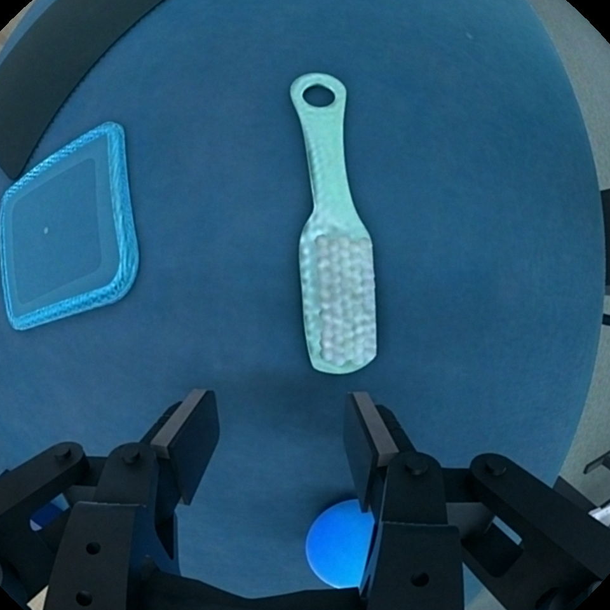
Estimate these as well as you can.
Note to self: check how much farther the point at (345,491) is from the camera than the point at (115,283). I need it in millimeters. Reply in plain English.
The camera's distance to the point at (345,491) is greater than its distance to the point at (115,283) by 23 millimetres.

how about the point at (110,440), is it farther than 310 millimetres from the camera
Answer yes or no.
no

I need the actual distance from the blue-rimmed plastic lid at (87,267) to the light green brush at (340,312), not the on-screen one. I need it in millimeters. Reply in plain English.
The distance of the blue-rimmed plastic lid at (87,267) from the light green brush at (340,312) is about 144 millimetres.

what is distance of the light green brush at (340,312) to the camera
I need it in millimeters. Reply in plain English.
From the lens, the light green brush at (340,312) is about 124 millimetres away.

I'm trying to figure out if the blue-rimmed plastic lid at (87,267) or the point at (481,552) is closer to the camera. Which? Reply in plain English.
From the camera's viewpoint, the closer of the blue-rimmed plastic lid at (87,267) and the point at (481,552) is the point at (481,552).

